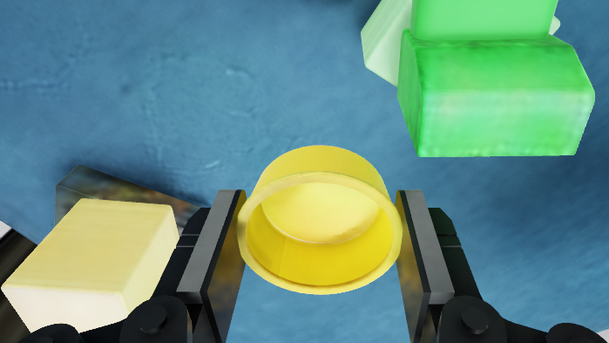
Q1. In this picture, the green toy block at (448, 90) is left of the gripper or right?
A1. Right

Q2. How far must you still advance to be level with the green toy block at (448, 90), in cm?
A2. 4.5 centimetres

